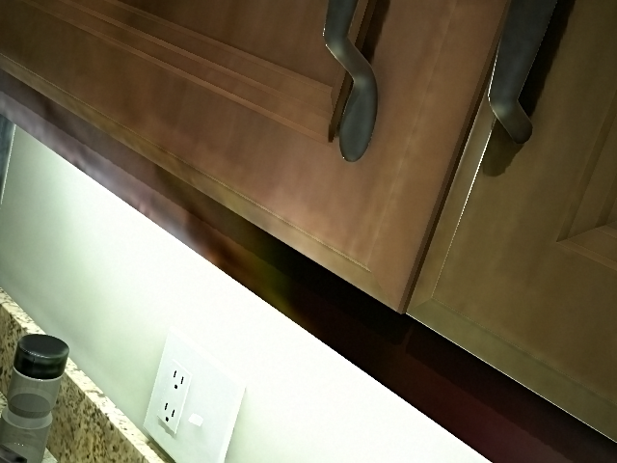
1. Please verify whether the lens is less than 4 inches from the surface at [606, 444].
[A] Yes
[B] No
[B] No
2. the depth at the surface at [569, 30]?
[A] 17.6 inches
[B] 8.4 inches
[B] 8.4 inches
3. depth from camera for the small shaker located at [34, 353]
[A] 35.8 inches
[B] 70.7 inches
[A] 35.8 inches
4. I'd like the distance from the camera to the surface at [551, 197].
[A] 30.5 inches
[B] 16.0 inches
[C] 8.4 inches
[C] 8.4 inches
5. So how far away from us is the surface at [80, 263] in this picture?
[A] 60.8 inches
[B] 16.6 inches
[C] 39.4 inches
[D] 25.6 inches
[C] 39.4 inches
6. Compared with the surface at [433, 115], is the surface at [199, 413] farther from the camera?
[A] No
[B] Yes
[B] Yes
